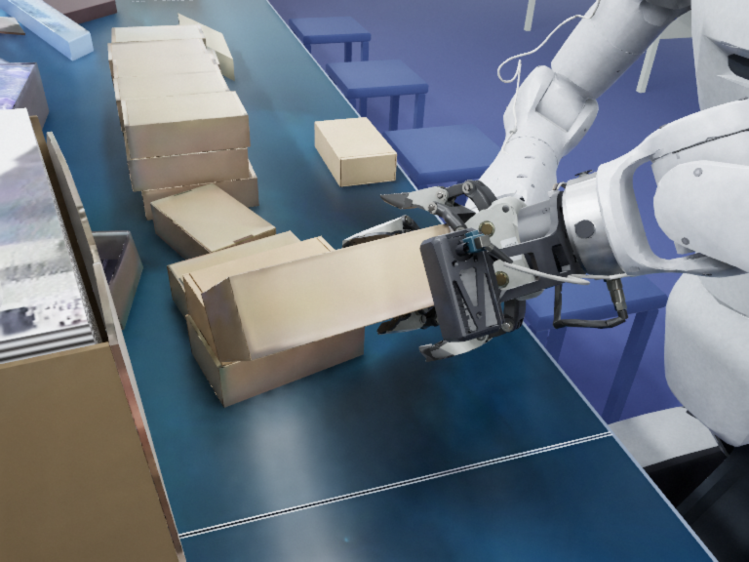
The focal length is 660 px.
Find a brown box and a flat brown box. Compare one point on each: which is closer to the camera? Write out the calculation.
Brown box: pixel (335, 283), depth ≈ 48.7 cm
Flat brown box: pixel (191, 231), depth ≈ 97.0 cm
Comparison: 48.7 < 97.0
Closer: brown box
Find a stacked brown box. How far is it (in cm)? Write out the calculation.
Position in the image: (206, 162)
Edge pixels: (127, 162), (247, 149)
Apparent span = √((247 − 127)² + (162 − 149)²) = 121 px
Real span ≈ 18.8 cm
Distance from the camera = focal length × real span ÷ apparent span = 660 × 18.8 ÷ 121 = 102.5 cm
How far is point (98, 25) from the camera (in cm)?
205.8
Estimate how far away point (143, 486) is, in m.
0.469
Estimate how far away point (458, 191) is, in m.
0.516
